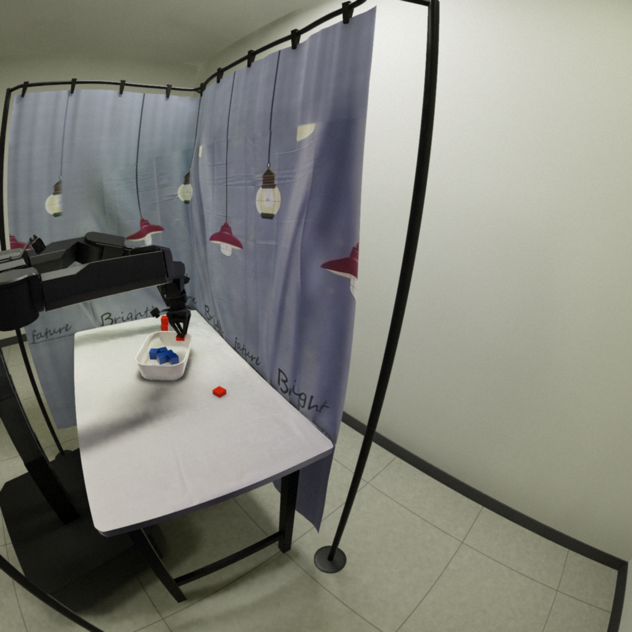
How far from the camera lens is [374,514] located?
1.313m

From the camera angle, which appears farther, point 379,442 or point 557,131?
point 379,442

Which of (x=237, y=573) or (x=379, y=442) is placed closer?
(x=237, y=573)

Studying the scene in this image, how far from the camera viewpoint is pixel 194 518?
1.174m

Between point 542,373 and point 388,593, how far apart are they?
1.111 m

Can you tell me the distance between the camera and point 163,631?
636mm

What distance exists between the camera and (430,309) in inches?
55.82

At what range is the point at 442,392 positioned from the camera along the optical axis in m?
1.443

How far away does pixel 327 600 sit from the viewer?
2.896 ft

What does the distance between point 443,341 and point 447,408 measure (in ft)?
1.140

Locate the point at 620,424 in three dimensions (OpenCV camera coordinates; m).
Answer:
(1.254, 0.446, 0.819)

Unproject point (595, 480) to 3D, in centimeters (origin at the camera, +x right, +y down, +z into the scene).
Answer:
(126.2, 74.4, 89.5)

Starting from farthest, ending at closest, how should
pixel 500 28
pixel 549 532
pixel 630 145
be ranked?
pixel 549 532 > pixel 500 28 > pixel 630 145

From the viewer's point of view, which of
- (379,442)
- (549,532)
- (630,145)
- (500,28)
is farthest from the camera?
(379,442)

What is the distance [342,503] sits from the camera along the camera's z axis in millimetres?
1369

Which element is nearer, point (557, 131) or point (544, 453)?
point (557, 131)

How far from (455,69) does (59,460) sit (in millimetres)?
2513

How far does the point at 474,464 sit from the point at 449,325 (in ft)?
2.455

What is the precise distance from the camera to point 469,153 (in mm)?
1113

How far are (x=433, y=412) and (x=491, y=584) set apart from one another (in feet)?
3.090

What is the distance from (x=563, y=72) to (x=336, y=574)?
2.230 metres

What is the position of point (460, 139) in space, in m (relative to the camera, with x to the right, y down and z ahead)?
(0.622, -0.758, 1.123)

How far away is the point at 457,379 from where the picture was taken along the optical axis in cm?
137.6
